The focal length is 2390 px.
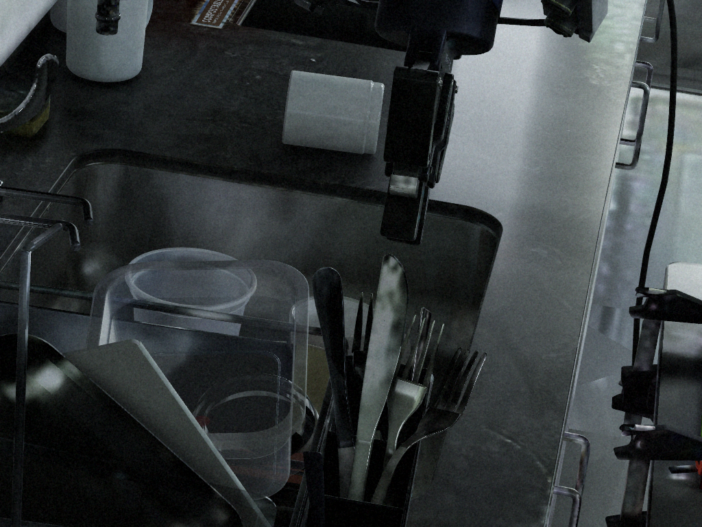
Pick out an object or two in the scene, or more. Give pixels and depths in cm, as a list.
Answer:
- white mug [321, 108]: 220.0 cm
- fork [408, 392]: 145.7 cm
- table knife [333, 288]: 146.4 cm

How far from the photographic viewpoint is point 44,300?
2148mm

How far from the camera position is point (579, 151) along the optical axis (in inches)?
90.56

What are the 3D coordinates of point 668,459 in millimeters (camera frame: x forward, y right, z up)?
(1995, 266, -164)

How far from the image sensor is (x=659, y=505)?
6.446 feet

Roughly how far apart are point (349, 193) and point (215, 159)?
0.129m

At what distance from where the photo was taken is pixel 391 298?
4.771 feet

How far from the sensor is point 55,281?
217.9cm

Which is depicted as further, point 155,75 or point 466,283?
point 155,75

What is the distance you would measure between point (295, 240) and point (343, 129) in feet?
0.366

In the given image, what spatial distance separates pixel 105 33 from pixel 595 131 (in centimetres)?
61.9

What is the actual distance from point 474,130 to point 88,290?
0.408 metres

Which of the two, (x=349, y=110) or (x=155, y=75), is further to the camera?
(x=155, y=75)

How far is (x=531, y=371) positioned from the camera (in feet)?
6.199

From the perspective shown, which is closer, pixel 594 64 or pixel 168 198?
pixel 168 198

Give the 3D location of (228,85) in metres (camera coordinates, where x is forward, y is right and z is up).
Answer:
(2.360, -0.121, 0.176)

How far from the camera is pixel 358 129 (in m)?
2.203

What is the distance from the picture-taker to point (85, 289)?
222.7cm
